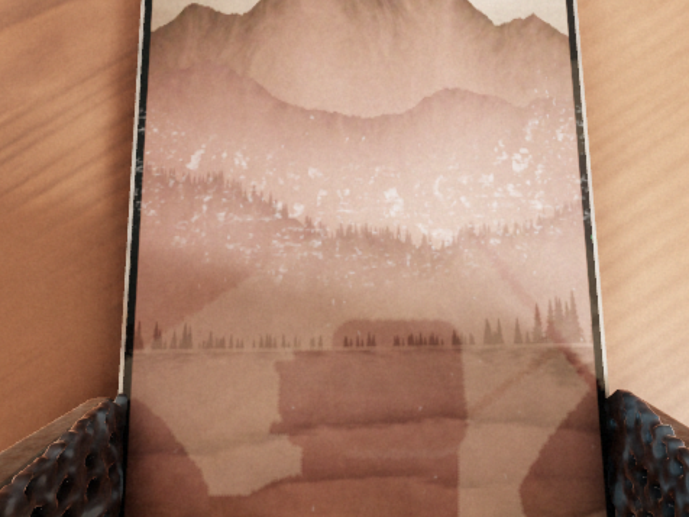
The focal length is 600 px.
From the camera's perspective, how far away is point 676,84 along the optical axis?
125 millimetres

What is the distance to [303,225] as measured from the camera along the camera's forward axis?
0.332ft

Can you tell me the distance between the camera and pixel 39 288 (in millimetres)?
118

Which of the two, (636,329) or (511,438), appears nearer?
(511,438)

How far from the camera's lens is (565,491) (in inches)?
3.59

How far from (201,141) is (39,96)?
4.1cm

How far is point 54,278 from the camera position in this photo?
0.118 metres

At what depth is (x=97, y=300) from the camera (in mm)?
118

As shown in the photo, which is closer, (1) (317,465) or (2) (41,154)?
(1) (317,465)

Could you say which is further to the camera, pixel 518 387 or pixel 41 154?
pixel 41 154

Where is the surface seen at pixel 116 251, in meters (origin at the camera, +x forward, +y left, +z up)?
(0.119, 0.044, 0.001)

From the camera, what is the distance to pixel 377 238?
10.0 centimetres

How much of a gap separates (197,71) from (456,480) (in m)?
0.081

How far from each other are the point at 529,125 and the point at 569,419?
0.162ft

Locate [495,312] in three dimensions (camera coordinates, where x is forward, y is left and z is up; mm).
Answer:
(97, -25, -9)

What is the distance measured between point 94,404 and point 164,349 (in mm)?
13

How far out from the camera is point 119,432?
9.4 cm

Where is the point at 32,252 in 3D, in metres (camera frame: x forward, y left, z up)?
(0.119, 0.059, 0.001)

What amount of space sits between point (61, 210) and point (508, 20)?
9.1 cm

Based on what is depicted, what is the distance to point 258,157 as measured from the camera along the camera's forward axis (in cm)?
10.4

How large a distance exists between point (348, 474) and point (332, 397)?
0.039 feet
